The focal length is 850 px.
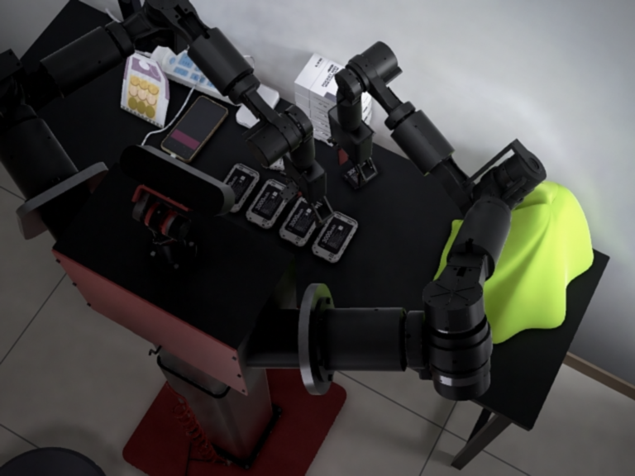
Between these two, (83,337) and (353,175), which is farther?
(83,337)

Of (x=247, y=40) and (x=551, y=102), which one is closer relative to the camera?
(x=551, y=102)

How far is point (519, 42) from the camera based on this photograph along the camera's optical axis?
145.4 cm

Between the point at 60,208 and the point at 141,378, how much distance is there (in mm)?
1220

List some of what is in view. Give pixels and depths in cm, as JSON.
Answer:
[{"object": "black battery", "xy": [301, 227], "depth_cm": 182.5}, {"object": "phone", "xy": [205, 126], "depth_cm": 192.9}]

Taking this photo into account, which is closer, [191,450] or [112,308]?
[112,308]

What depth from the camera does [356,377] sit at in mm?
2466

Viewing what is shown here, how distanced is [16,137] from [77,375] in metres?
1.272

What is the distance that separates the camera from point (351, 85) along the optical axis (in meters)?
1.490

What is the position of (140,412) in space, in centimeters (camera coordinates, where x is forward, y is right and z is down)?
(241.8, -50.0, 49.5)

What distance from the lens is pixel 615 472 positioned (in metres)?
2.366

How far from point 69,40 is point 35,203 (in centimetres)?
87.2

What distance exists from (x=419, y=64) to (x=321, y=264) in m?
0.463

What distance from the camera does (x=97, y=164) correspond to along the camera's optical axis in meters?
1.327

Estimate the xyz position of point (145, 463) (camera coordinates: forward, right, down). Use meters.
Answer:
(2.324, -0.469, 0.613)

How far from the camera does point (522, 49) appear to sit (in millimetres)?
1465

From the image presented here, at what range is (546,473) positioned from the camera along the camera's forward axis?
7.750ft

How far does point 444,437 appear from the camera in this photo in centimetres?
239.9
